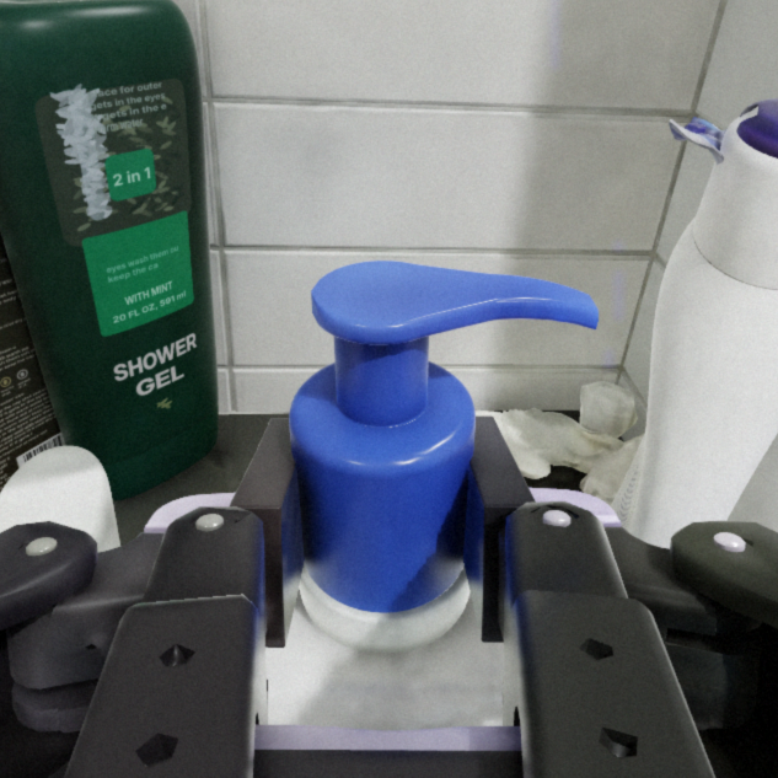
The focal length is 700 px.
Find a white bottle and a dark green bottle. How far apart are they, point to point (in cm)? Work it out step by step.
White bottle: pixel (768, 301), depth ≈ 15.3 cm
Dark green bottle: pixel (125, 112), depth ≈ 25.4 cm
Gap in the image plane ≈ 19.0 cm
Depth gap = 25.4 − 15.3 = 10.1 cm
Straight-line distance = √(gap in the image plane² + depth gap²) = √(19.0² + 10.1²) = 21.5 cm
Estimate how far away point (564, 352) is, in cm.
40.0
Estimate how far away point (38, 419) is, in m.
0.34
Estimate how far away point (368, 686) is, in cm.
11.3
